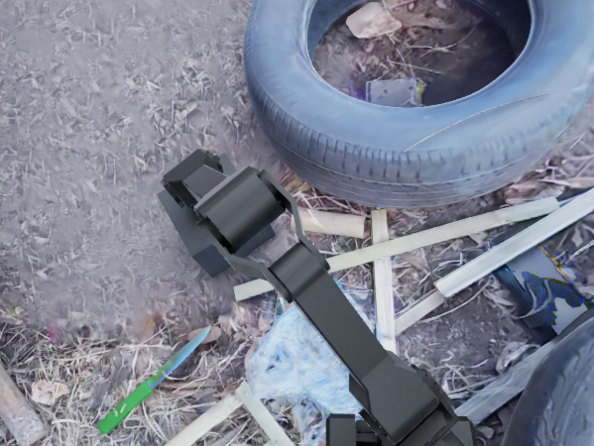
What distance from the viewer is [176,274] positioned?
89.5 centimetres

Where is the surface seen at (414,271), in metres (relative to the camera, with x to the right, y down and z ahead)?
(0.199, 0.082, 0.840)

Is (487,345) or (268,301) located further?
(268,301)

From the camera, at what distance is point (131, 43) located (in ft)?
3.41

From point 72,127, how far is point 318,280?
0.75 metres

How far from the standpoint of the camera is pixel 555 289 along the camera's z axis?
77.9 cm

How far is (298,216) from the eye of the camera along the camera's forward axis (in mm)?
436

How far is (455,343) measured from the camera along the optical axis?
785mm

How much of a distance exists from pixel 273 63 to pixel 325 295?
0.51 metres

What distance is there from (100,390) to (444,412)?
577 mm

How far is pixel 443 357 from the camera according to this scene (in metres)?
0.78

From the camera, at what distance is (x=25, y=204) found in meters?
0.90

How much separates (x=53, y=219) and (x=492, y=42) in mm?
926

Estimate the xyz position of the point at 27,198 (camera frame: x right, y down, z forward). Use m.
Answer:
(-0.514, -0.046, 0.901)

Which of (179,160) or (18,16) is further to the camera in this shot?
(18,16)

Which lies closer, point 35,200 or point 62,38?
point 35,200

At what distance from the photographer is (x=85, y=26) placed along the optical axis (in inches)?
41.50
